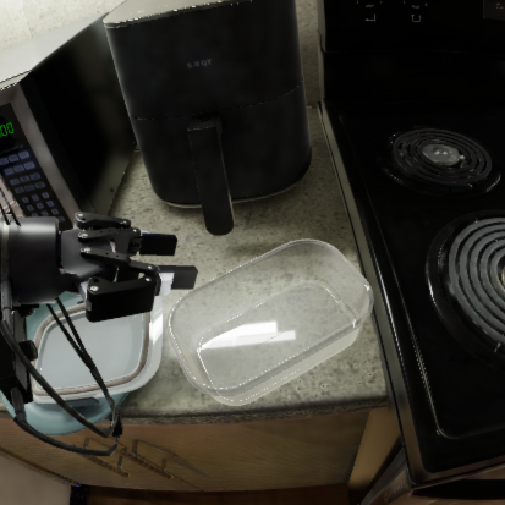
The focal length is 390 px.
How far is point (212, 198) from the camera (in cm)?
46.7
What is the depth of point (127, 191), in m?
0.62
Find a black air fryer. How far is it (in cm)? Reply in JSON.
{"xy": [218, 38], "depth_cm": 37.9}
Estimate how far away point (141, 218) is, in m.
0.57
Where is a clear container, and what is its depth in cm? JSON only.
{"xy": [311, 290], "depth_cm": 46.3}
